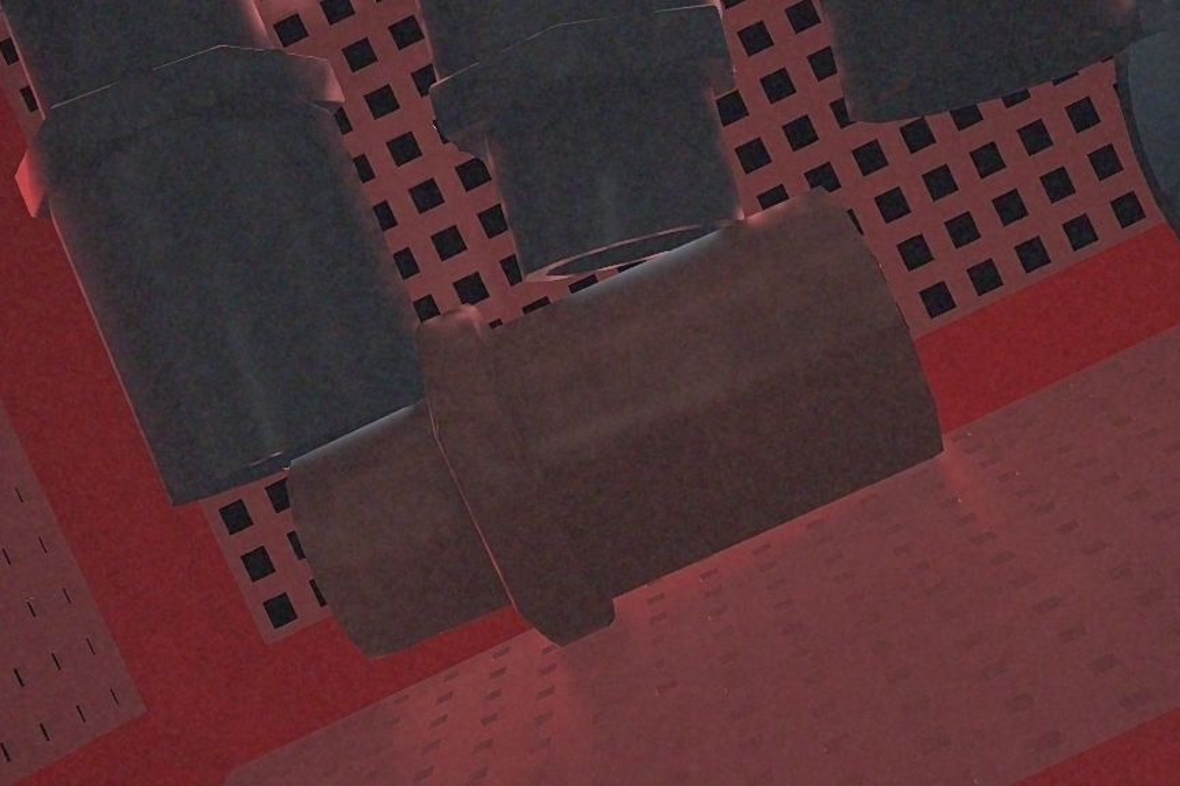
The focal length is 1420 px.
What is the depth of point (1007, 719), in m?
0.120
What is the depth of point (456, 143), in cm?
18.8
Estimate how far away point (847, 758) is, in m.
0.126
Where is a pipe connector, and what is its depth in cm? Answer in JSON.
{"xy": [556, 437], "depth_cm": 17.2}
